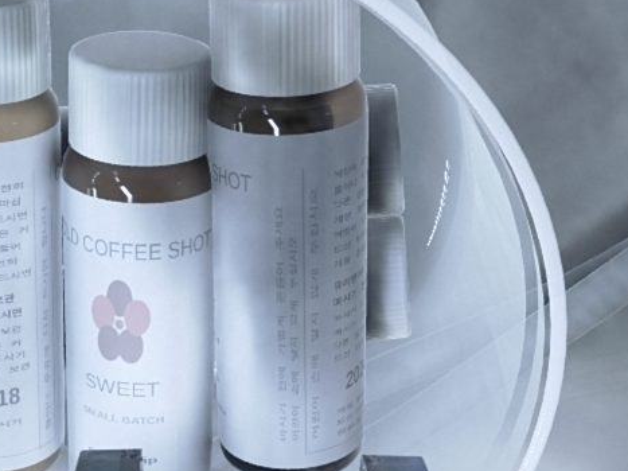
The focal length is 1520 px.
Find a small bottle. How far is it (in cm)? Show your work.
Location: (291, 263)
Edge pixels: (212, 238), (367, 238)
Span in the image = 367 - 212 = 155 px
Physical span ≈ 2.3 cm
Distance = focal length · physical span / span in the image = 1520 · 2.3 / 155 = 22.6 cm
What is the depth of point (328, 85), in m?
0.210
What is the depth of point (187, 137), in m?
0.216
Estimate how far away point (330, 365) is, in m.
0.230
